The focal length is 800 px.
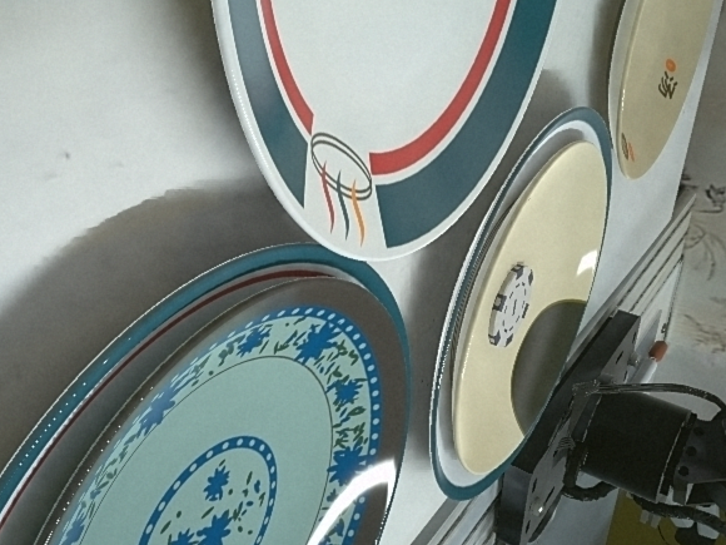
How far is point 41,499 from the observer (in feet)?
0.50

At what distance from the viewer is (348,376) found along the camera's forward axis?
23.8 centimetres

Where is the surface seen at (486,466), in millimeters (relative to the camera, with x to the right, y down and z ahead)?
(56, 88, 366)

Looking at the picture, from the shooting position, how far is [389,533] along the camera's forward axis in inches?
13.95

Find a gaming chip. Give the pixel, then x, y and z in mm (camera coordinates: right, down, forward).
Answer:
[511,308], at (65, 16, 359)

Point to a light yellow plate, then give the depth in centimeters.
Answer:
(481, 409), 37.0 centimeters

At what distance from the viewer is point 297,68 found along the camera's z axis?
185 millimetres

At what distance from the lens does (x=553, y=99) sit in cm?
36.7

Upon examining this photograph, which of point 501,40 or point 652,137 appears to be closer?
point 501,40

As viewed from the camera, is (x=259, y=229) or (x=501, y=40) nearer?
(x=259, y=229)

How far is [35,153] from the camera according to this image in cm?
14.3

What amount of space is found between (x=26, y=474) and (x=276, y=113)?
8.8 centimetres

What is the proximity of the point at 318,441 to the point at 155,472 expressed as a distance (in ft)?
0.23

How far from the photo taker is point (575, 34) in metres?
0.36

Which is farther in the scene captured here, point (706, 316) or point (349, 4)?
point (706, 316)

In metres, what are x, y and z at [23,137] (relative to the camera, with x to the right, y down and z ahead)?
(-0.061, -0.024, 0.140)

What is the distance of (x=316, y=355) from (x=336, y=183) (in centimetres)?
5.0

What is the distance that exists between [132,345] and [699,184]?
719 millimetres

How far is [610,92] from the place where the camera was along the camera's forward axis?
15.88 inches
